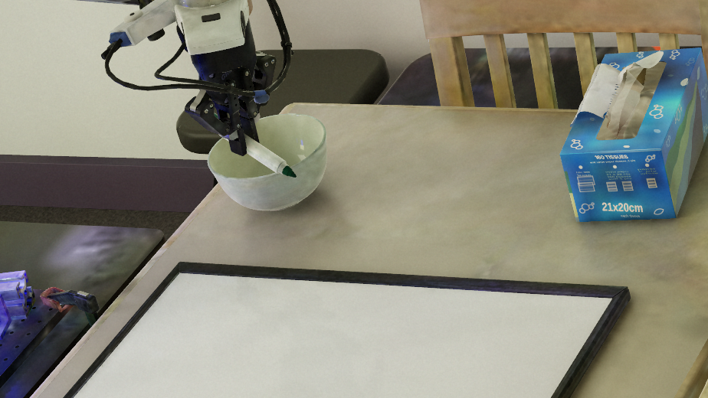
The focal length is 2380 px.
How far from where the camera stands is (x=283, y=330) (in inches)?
104.96

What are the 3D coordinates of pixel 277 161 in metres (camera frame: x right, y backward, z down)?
(-0.088, -2.760, -0.043)

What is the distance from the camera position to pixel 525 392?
2.448 m

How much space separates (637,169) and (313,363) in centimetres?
42.5

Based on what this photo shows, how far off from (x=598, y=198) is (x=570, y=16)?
1.308ft

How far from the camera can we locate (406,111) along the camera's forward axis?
3.058m

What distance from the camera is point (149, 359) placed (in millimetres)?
2688

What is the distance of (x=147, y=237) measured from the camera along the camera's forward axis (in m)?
3.004

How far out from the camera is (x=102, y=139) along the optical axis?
458.2cm

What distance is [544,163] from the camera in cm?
285.8

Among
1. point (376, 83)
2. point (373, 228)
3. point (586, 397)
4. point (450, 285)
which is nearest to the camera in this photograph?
point (586, 397)

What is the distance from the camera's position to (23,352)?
282.5cm

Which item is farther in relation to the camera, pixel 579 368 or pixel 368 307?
pixel 368 307

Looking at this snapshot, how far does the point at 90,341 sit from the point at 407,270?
38.2cm

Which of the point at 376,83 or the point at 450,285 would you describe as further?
the point at 376,83

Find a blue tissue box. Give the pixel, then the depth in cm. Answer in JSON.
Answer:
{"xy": [640, 166], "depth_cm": 265.5}

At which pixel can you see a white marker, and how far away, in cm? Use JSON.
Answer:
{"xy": [252, 144], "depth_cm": 277.7}

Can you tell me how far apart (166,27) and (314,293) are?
5.599 feet

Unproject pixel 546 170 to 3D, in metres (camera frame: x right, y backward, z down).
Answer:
(0.230, -2.843, -0.034)
